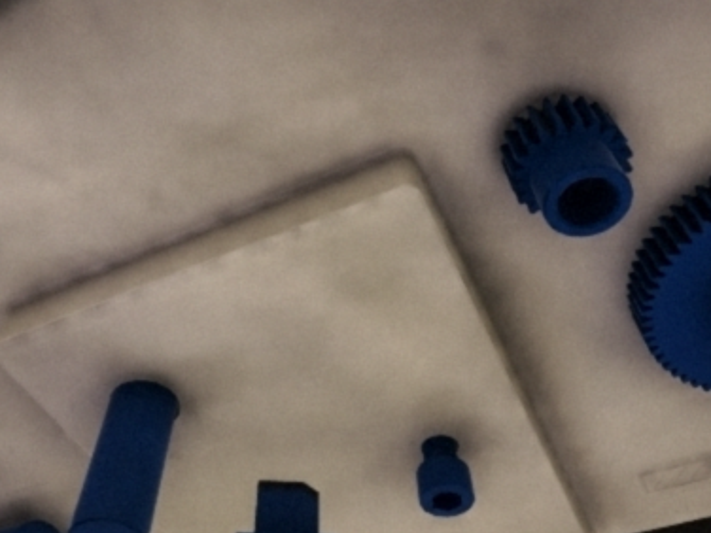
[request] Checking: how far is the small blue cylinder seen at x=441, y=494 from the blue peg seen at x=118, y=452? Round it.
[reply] Straight line: 0.08 meters.
